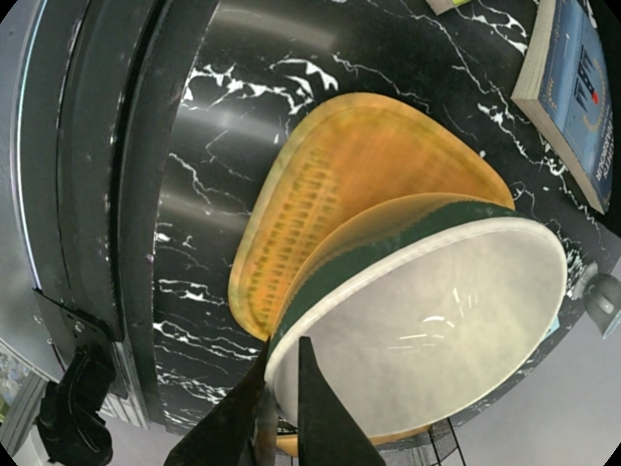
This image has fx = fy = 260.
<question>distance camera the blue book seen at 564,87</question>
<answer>The depth is 0.100 m.</answer>
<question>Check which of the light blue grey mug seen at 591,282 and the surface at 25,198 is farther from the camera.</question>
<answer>The light blue grey mug seen at 591,282 lies farther out.</answer>
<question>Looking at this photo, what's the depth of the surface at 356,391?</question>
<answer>Its depth is about 0.150 m.</answer>
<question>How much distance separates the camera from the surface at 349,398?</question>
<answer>About 0.144 m from the camera.</answer>
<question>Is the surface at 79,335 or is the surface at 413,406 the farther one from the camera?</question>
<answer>It would be the surface at 79,335.</answer>
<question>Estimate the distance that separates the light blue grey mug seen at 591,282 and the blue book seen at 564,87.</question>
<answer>Just about 0.309 m.</answer>
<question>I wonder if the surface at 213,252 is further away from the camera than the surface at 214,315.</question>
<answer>no</answer>
